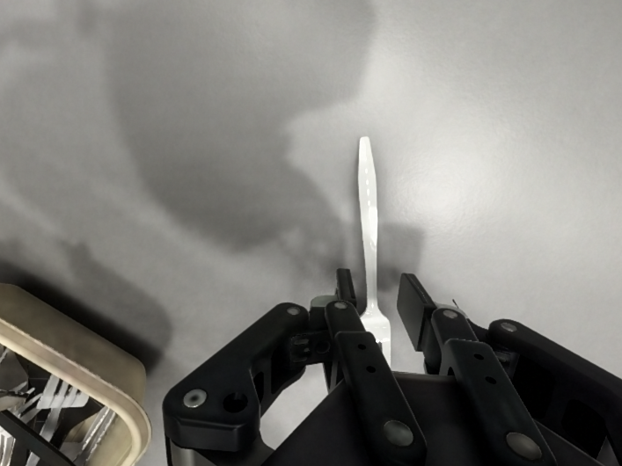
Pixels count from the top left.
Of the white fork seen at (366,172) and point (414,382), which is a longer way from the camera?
The white fork seen at (366,172).
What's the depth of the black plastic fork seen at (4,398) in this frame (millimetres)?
130 millimetres.
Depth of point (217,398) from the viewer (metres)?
0.076 metres.
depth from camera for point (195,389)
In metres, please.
0.078 metres.
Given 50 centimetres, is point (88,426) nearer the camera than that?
Yep.
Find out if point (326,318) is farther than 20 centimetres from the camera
Nope.
